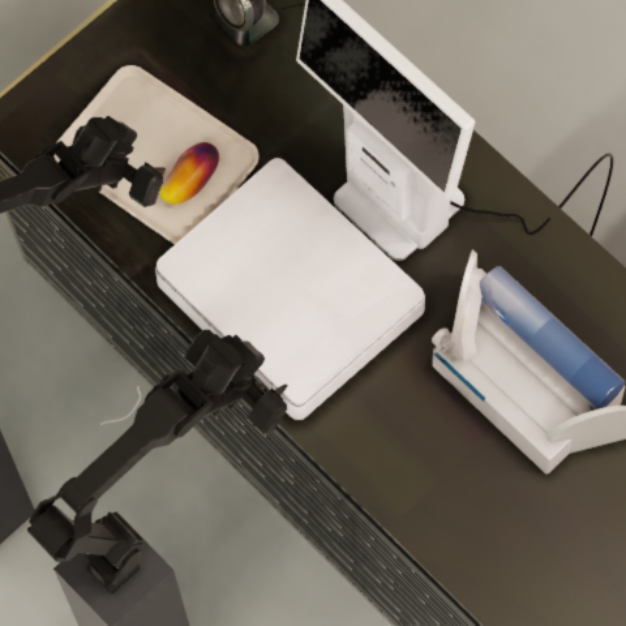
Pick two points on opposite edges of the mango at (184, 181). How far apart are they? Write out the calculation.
Actual size ≈ 12.9 cm
Edge pixels: (170, 203), (210, 143)
Size in the image = √((210 − 170)² + (203 − 143)²) = 72 px
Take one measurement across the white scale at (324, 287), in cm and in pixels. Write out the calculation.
Actual size ≈ 37.5 cm
Edge pixels: (214, 211), (366, 363)
Size in the image = √((366 − 214)² + (363 − 211)²) = 215 px
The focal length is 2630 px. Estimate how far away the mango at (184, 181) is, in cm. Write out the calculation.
Distance = focal length × actual size ÷ size in the image = 2630 × 12.9 ÷ 72 = 471.2 cm
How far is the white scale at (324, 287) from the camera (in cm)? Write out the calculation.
Distance = focal length × actual size ÷ size in the image = 2630 × 37.5 ÷ 215 = 458.7 cm
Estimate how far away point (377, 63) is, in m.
4.085
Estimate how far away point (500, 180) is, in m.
4.647
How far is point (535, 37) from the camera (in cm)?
566.6
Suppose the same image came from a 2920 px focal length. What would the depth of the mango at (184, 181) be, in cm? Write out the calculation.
Distance = focal length × actual size ÷ size in the image = 2920 × 12.9 ÷ 72 = 523.2 cm
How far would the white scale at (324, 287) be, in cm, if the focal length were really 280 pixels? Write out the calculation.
Distance = focal length × actual size ÷ size in the image = 280 × 37.5 ÷ 215 = 48.8 cm
